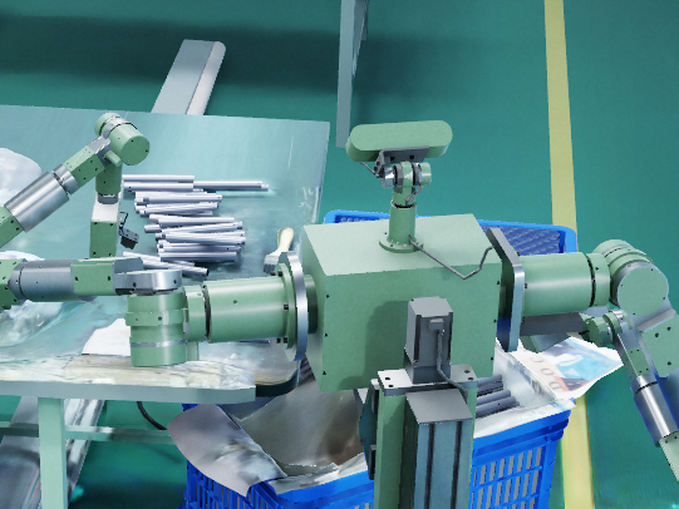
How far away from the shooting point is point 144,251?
3889mm

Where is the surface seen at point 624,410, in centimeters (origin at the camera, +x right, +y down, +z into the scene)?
(68.3, 37.4, 495.8)

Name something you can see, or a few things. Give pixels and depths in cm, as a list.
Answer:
- blue basket [308,507]: 358.5 cm

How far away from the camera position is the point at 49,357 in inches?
139.00

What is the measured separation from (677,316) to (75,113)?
1.698 meters

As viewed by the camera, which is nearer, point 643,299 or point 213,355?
point 643,299

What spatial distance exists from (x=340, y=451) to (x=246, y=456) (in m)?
0.544

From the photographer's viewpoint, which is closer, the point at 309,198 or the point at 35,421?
the point at 309,198

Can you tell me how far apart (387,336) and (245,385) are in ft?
1.492

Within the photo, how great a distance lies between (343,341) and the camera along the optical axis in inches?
121.35

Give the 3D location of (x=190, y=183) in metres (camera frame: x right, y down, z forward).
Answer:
(-0.294, -0.140, 4.083)

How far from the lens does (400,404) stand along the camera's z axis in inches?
118.26

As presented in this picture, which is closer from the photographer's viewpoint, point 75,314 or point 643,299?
point 643,299

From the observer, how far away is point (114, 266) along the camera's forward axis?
3.088m

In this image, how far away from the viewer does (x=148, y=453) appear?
472.5cm

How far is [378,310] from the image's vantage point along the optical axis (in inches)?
120.87

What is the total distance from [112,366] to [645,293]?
3.018ft

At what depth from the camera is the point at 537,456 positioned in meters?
3.883
